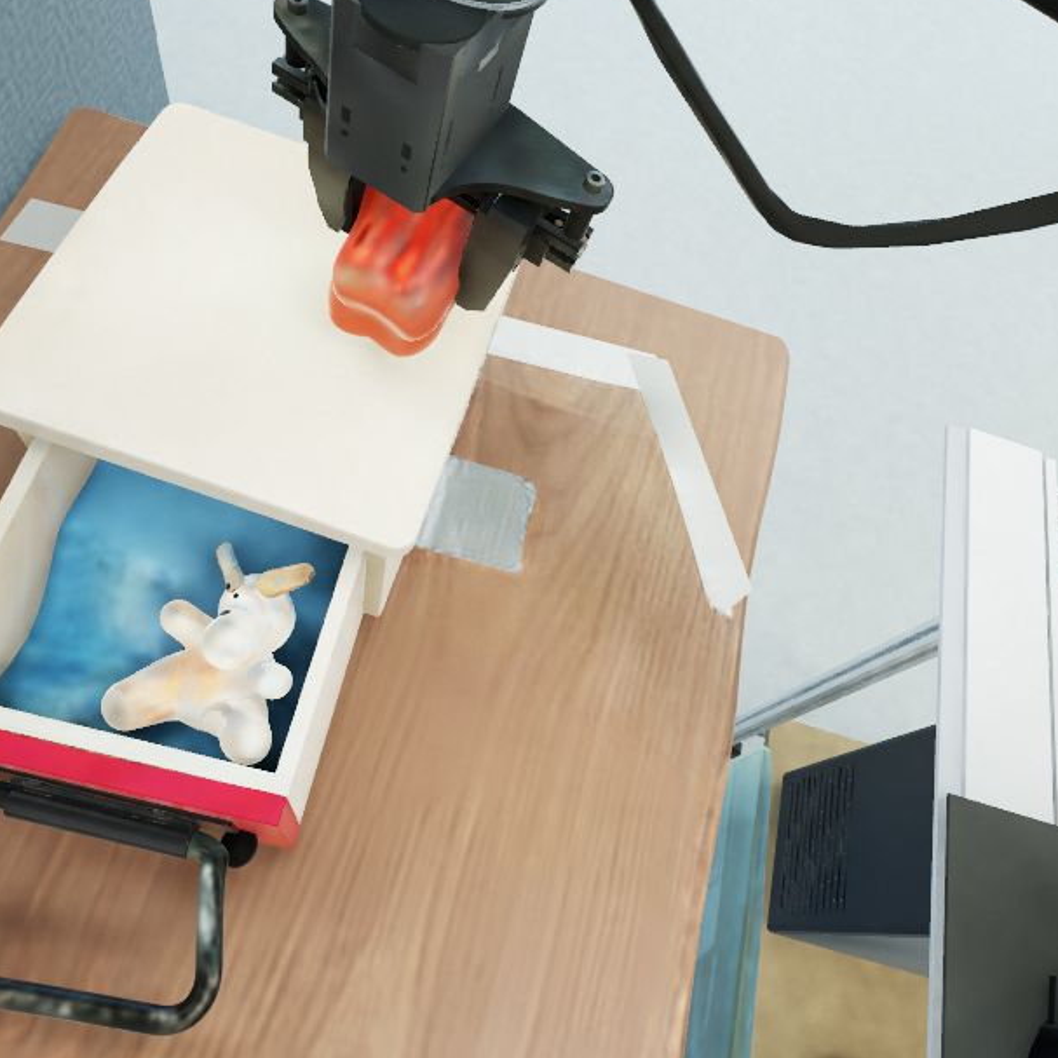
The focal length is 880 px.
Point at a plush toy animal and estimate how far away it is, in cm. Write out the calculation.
Position in the image: (222, 703)
Edge pixels: (187, 725), (235, 555)
Size in pixels = √((235 - 187)² + (725 - 555)²) = 177 px
Physical size ≈ 5.8 cm
Distance from the camera = focal length · physical size / size in pixels = 880 · 5.8 / 177 = 28.8 cm
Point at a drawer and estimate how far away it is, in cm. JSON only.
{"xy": [150, 806], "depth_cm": 27.2}
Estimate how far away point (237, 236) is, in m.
0.32
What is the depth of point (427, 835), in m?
0.35
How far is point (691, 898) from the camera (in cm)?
35.5
